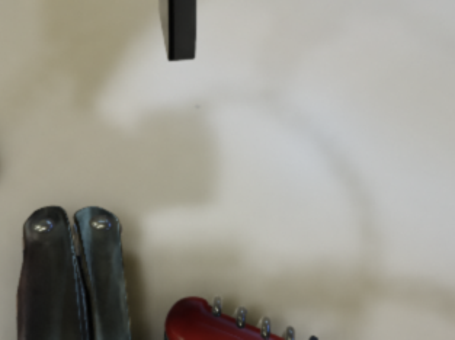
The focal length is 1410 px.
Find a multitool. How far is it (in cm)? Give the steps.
Position in the image: (87, 262)
Opposite edges: (20, 273), (124, 273)
Apparent span = 124 - 20 = 104 px
True span ~ 3.1 cm
Depth = focal length * true span / apparent span = 1410 * 3.1 / 104 = 42.0 cm
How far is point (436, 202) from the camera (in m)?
0.456
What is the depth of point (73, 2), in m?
0.540
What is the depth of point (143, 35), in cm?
52.4
